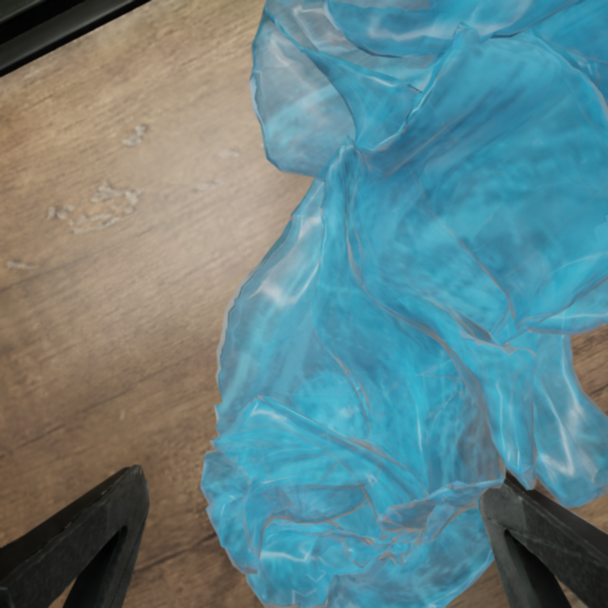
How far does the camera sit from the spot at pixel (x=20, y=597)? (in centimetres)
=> around 6.4 cm
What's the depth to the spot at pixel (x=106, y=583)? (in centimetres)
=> around 9.2 cm
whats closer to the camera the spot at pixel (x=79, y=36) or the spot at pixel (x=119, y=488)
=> the spot at pixel (x=119, y=488)
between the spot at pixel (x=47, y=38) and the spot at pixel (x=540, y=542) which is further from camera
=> the spot at pixel (x=47, y=38)
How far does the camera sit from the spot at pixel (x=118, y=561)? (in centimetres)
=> around 9.5 cm
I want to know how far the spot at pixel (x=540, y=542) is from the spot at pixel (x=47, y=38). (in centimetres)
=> around 23.1 cm
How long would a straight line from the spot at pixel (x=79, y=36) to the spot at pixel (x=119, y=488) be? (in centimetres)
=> around 17.4 cm
